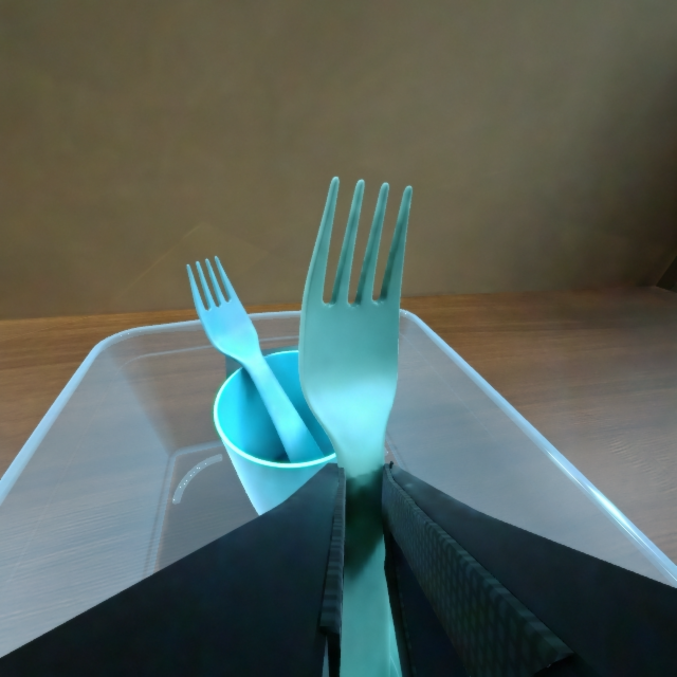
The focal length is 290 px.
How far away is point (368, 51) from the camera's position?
0.285 metres

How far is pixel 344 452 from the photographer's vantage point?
0.216ft

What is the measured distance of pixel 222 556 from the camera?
0.025 m

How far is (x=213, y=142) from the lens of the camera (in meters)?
0.293

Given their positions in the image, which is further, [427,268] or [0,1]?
[427,268]

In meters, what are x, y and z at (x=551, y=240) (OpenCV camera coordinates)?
(0.340, -0.156, 0.465)

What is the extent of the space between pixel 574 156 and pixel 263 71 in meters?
0.410

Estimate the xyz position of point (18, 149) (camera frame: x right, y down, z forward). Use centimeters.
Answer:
(-28.7, -16.9, 26.1)

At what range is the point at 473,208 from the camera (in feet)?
1.325

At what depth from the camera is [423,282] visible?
452 millimetres

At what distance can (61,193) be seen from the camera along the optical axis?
285mm

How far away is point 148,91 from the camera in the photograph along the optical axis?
262 millimetres

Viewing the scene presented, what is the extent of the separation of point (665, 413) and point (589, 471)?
14.0 centimetres

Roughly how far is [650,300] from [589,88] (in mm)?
378

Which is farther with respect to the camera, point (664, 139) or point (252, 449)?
point (664, 139)

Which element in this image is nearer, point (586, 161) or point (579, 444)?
point (579, 444)

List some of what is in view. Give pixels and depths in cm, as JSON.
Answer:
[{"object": "green fork", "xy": [354, 342], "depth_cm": 6.9}, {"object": "light blue fork", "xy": [222, 321], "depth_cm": 15.6}]

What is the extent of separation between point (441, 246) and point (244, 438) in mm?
379
